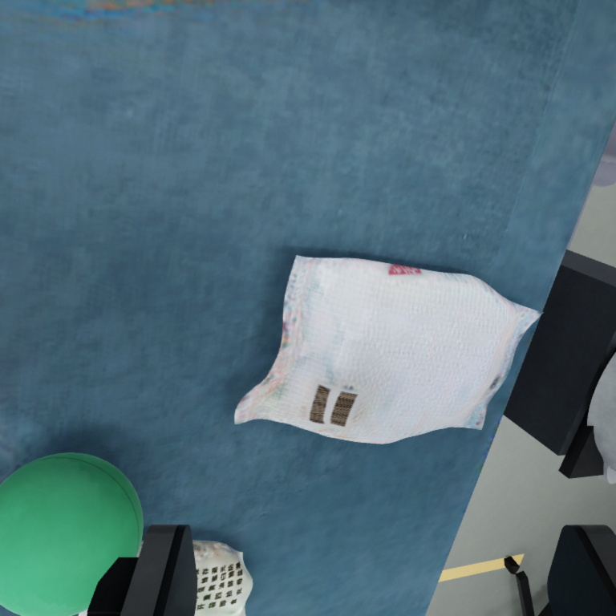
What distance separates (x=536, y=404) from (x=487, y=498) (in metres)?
1.473

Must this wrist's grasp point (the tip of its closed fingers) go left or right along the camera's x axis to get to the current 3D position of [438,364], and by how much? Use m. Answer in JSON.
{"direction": "right", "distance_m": 0.056}

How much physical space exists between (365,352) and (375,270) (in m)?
0.039

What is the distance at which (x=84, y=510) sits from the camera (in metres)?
0.218

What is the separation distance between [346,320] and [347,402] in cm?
4.3

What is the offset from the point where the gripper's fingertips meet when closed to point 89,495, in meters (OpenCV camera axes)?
(-0.098, 0.026, 0.112)

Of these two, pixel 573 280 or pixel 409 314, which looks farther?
pixel 573 280

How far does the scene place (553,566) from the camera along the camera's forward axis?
110 mm

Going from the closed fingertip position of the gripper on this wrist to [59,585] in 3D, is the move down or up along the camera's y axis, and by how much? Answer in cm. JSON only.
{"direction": "down", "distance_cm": 5.5}

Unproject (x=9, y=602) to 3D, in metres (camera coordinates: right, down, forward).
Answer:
(-0.112, 0.110, 0.213)

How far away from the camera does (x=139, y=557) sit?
0.096 meters

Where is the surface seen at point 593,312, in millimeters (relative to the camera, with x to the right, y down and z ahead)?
(220, 3, 440)

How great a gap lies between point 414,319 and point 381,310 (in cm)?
2.1

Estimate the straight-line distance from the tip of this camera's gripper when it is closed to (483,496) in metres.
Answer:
1.842

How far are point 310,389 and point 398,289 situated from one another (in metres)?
0.064

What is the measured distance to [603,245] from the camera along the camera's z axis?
5.144ft

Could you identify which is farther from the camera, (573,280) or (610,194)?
(610,194)

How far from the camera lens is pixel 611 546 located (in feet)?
0.322

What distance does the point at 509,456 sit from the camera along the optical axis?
1.766 m

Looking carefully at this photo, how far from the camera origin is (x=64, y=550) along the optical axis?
0.689ft

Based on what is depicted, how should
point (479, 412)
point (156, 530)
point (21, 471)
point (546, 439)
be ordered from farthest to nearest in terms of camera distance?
point (546, 439)
point (479, 412)
point (21, 471)
point (156, 530)

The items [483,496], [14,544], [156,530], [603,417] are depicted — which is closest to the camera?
[156,530]

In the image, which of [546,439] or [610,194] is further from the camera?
[610,194]

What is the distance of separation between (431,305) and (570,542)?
188mm

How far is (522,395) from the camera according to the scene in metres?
0.490

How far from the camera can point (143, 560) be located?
9.6 centimetres

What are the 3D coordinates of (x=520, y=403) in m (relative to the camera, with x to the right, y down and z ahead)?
(0.183, 0.083, 0.490)
